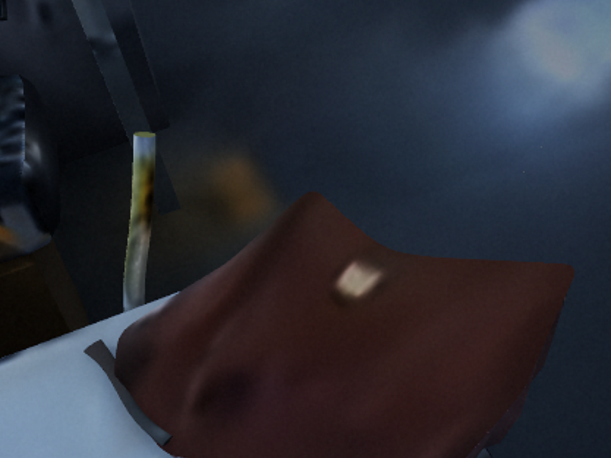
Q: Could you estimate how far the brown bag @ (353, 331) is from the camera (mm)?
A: Roughly 686 millimeters.
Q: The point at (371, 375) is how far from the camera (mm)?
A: About 675 millimeters.
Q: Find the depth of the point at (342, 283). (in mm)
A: Close to 700 millimeters.
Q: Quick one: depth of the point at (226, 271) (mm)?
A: Somewhere near 780 millimeters.
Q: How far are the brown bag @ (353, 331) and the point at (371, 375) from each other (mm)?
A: The distance is about 37 millimeters.
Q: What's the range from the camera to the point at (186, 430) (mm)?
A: Depth: 704 millimeters.
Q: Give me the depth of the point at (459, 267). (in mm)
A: 698 millimeters from the camera.
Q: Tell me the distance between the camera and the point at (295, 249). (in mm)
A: 747 millimeters from the camera.
